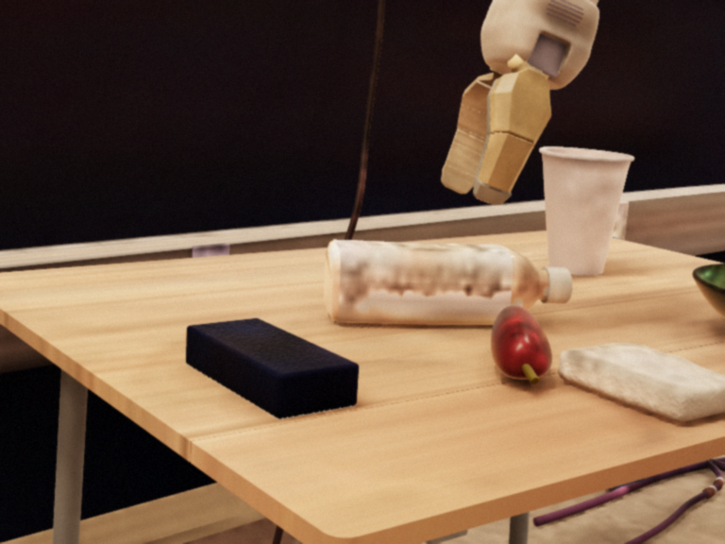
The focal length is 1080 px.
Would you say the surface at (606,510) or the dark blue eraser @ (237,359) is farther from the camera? The surface at (606,510).
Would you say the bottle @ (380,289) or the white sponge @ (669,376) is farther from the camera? The bottle.
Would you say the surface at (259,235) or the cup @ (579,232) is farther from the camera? The surface at (259,235).
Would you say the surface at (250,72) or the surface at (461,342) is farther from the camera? The surface at (250,72).
